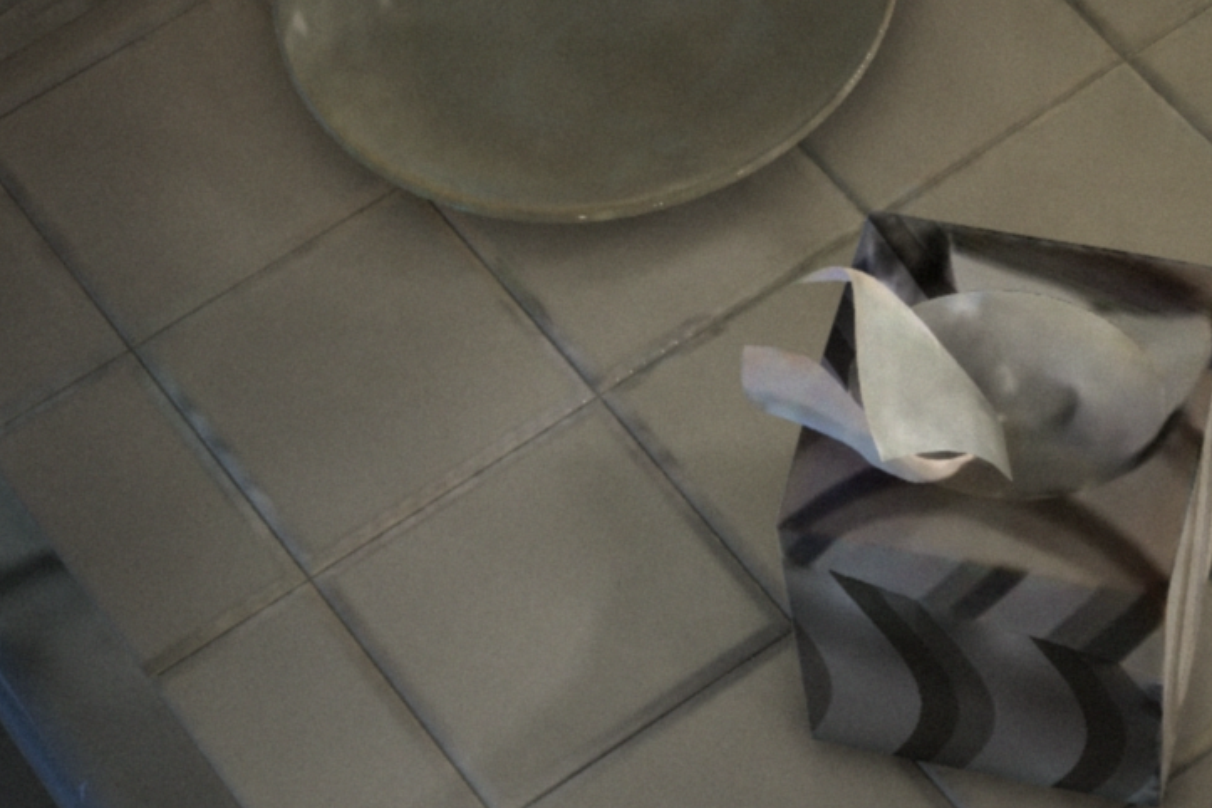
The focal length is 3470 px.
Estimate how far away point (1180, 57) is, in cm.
119.8
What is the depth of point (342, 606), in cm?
109.9
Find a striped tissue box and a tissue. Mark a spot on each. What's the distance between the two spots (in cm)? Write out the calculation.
Striped tissue box: pixel (907, 604), depth ~ 97.5 cm
Tissue: pixel (909, 376), depth ~ 94.1 cm
Offset across the image ~ 6.3 cm
Depth offset = 97.5 - 94.1 = 3.4 cm
Distance = sqrt(offset across the image**2 + depth offset**2) = sqrt(6.3**2 + 3.4**2) = 7.2 cm
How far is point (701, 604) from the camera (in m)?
1.093
